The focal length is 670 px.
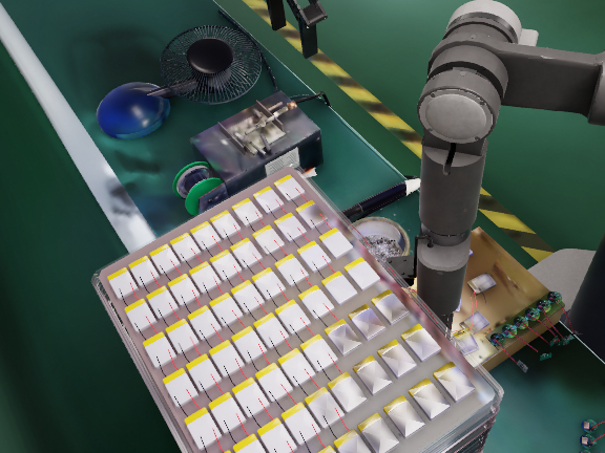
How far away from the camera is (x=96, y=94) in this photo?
3.837ft

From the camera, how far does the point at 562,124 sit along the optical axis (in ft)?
6.66

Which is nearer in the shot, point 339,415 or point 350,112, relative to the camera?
point 339,415

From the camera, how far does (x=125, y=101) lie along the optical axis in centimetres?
110.3

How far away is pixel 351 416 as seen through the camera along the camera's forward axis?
52.3cm

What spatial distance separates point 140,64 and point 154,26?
109mm

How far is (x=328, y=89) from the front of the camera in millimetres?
2217

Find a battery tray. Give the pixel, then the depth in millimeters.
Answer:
(419, 438), 508 millimeters

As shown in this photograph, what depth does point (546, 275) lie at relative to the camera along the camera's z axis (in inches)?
65.92

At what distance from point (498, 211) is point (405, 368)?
4.607 feet

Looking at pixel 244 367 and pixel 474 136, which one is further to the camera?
pixel 244 367

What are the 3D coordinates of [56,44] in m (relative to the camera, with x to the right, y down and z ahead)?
(-0.469, -0.347, 1.269)

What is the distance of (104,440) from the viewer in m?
0.80

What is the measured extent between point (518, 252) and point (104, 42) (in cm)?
114.6

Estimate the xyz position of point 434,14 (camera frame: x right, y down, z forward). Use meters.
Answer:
(0.465, -0.751, 2.399)

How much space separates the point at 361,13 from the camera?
8.014 ft

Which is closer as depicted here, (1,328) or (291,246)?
(291,246)

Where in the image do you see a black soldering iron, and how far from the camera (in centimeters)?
(402, 190), 96.3 centimeters

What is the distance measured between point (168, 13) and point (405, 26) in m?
1.28

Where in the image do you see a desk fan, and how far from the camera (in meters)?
(144,113), 1.089 meters
